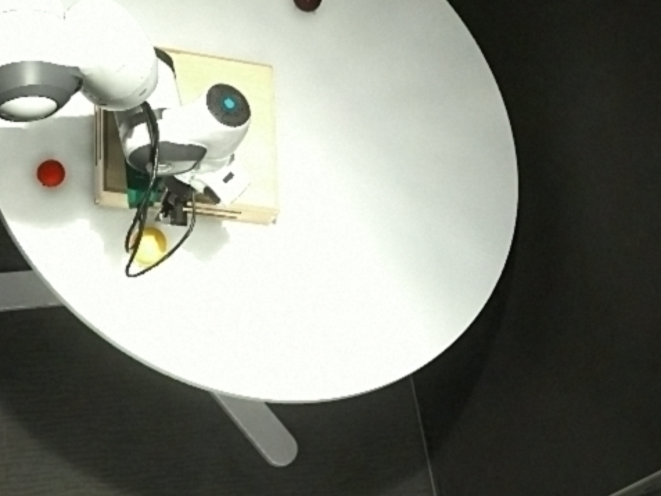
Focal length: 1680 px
From where the camera is, is the spot at x=567, y=381 the more distant one compared to the spot at x=87, y=93?
yes
What distance is the spot at x=585, y=452 from the camera at? Reply in plain English.
3.1m or so.
Okay, the spot at x=78, y=86 versus the spot at x=203, y=56: which one's closer to the camera? Reply in plain English.
Should be the spot at x=78, y=86.
Give me the range from the camera to the spot at x=54, y=464. Reply in plain English.
Roughly 3.3m from the viewpoint.
Quick one: depth of the spot at x=625, y=198? Reply in plain English.
The depth is 2.9m.
Find the distance between the spot at x=78, y=86 and the spot at x=203, y=56. Reply in plain English.
The distance is about 0.8m.
